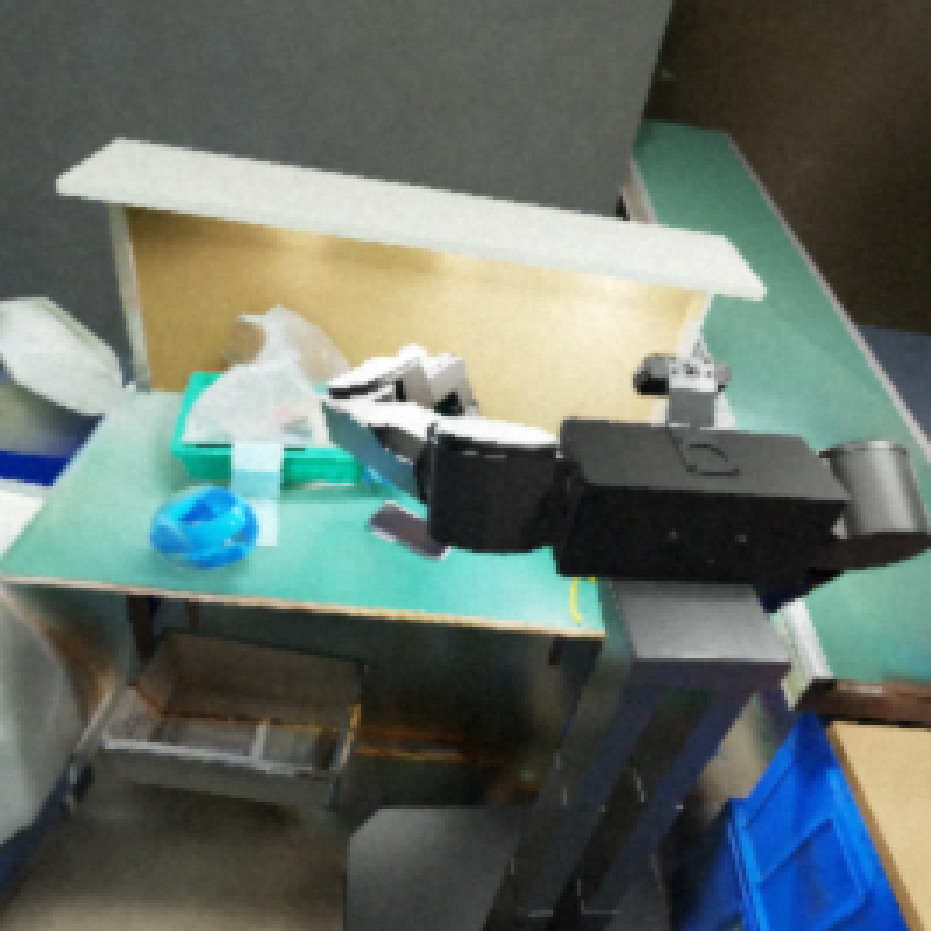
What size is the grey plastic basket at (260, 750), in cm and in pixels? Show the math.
Actual span ≈ 48.1 cm
Edges: (122, 698), (345, 736)
Apparent span = √((345 − 122)² + (736 − 698)²) = 226 px
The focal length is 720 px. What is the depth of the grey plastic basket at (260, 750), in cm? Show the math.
Distance = focal length × actual span / apparent span = 720 × 48.1 / 226 = 153.2 cm
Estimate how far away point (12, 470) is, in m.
1.67
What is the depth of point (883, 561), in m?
0.78
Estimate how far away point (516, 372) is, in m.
1.57
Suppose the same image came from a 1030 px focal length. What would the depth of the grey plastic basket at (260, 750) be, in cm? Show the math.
Distance = focal length × actual span / apparent span = 1030 × 48.1 / 226 = 219.2 cm
